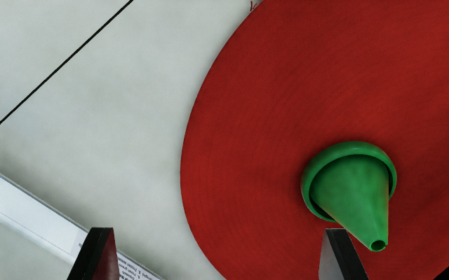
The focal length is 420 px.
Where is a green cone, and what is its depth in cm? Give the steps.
Pixel: (344, 178)
Edges: (311, 158), (387, 207)
Apparent span = sqrt((387 - 311)^2 + (207 - 158)^2) = 90 px
Real span: about 6.0 cm
Depth = focal length * real span / apparent span = 420 * 6.0 / 90 = 28.0 cm
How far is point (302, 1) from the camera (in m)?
0.249
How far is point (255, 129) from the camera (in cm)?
29.3
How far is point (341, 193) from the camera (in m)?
0.285
